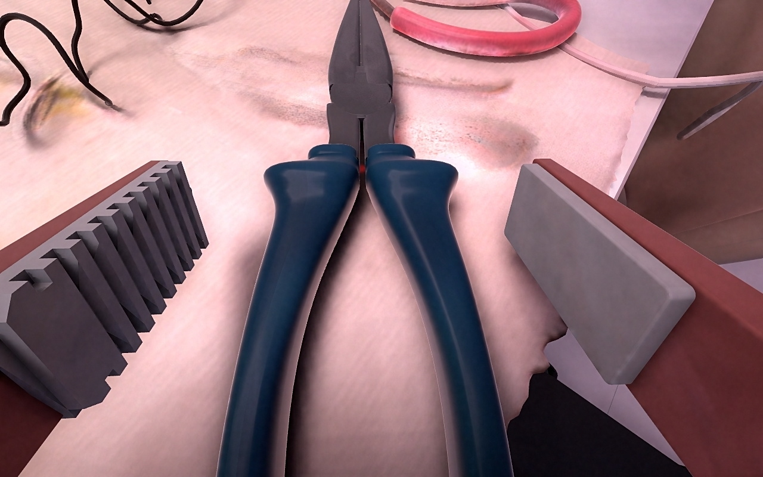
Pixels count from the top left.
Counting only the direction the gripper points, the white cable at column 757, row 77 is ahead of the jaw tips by 6.5 centimeters.
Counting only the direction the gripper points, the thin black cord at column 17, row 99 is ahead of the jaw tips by 5.9 centimeters.
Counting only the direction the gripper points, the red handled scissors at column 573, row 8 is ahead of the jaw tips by 9.7 centimeters.
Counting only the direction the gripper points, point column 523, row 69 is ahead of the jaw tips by 8.0 centimeters.
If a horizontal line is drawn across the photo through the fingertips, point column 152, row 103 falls above it.
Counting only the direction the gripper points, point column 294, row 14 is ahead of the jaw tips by 11.2 centimeters.
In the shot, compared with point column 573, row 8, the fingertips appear lower.
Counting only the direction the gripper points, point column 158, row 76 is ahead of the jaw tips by 7.7 centimeters.
